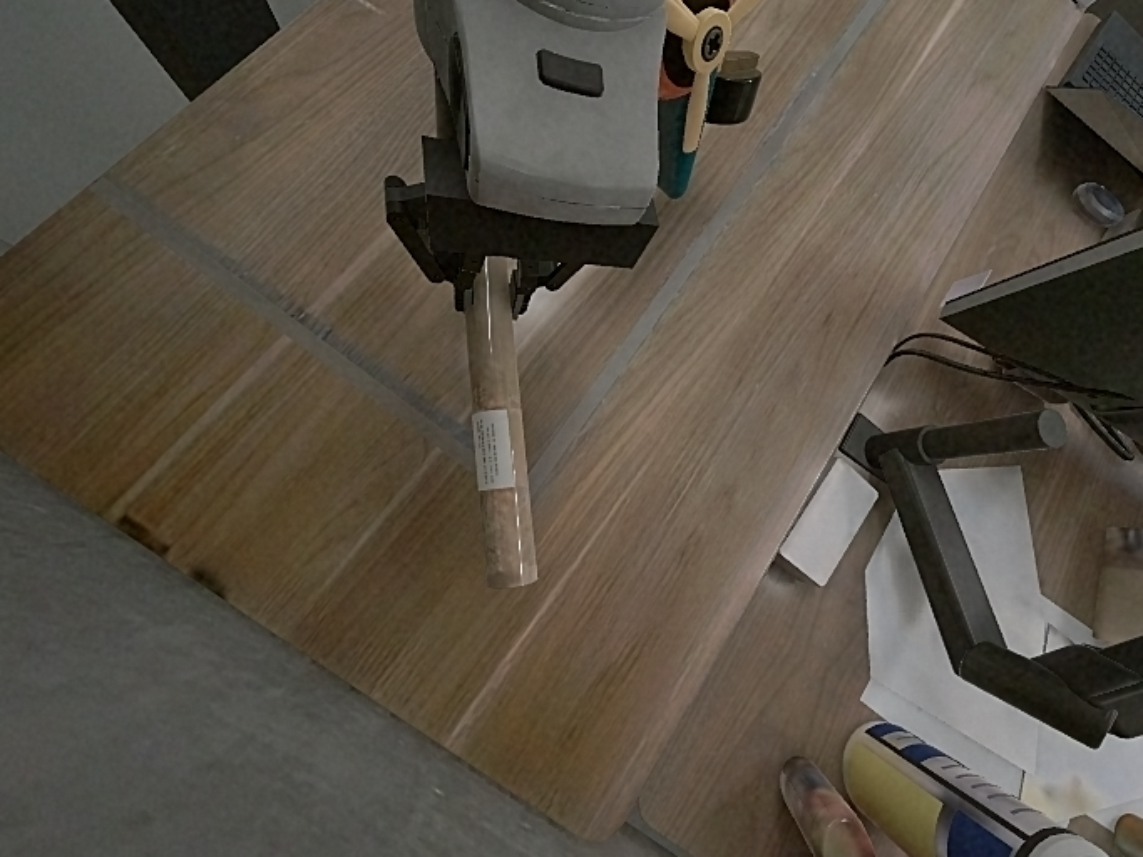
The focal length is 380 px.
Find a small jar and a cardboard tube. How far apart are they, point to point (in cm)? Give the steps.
Small jar: at (852, 847), depth ≈ 34.0 cm
Cardboard tube: at (506, 441), depth ≈ 28.1 cm
Difference in the image plane ≈ 46.9 cm
Depth difference = 34.0 − 28.1 = 5.9 cm
Total distance = √(difference in the image plane² + depth difference²) = √(46.9² + 5.9²) = 47.3 cm
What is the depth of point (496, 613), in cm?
35.5
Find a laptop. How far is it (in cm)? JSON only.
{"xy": [1108, 79], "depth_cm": 60.7}
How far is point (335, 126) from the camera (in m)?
0.386
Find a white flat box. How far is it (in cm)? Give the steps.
Location: (845, 514)
Edge pixels: (794, 577), (856, 474)
Size in the image = √((856 − 794)² + (577 − 474)²) = 120 px
Actual size ≈ 13.8 cm
Distance from the camera = focal length × actual size ÷ size in the image = 380 × 13.8 ÷ 120 = 43.7 cm
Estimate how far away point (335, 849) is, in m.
0.217
